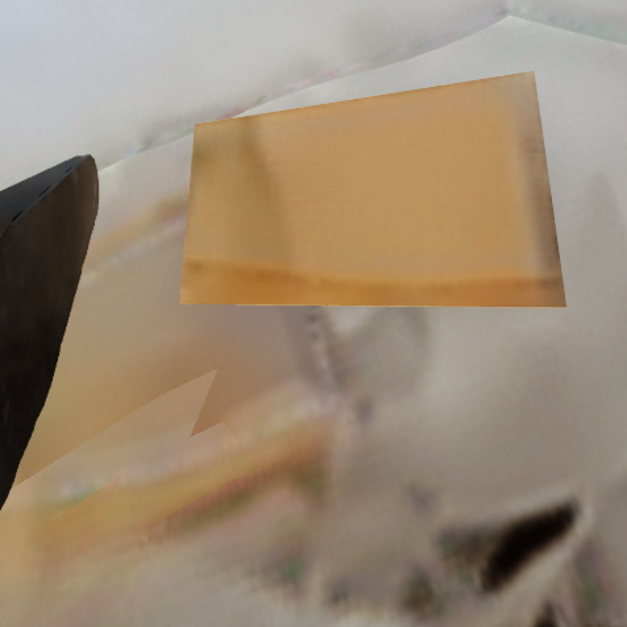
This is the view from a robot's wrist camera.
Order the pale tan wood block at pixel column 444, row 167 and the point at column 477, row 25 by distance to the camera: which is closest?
The pale tan wood block at pixel column 444, row 167
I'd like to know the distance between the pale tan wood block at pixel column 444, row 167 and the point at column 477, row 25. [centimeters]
5.3 cm
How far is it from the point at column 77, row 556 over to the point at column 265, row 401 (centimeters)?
3.3 cm
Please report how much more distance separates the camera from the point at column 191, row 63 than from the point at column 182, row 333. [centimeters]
2.4 cm
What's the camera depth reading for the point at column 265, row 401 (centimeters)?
13.8 cm
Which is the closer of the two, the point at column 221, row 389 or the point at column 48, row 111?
The point at column 221, row 389
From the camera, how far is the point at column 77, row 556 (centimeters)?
12.8 cm
